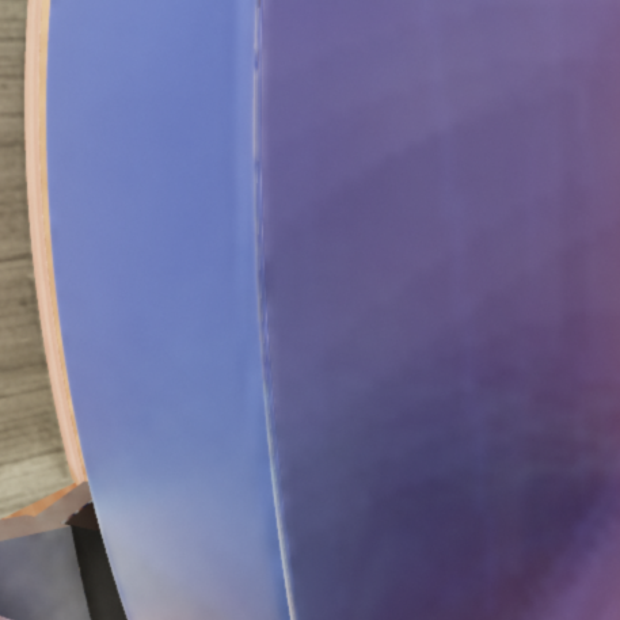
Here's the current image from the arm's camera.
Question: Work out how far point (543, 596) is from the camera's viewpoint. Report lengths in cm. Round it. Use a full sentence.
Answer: Point (543, 596) has a depth from the camera of 6 centimetres.

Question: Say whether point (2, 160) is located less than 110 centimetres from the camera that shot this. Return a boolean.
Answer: True

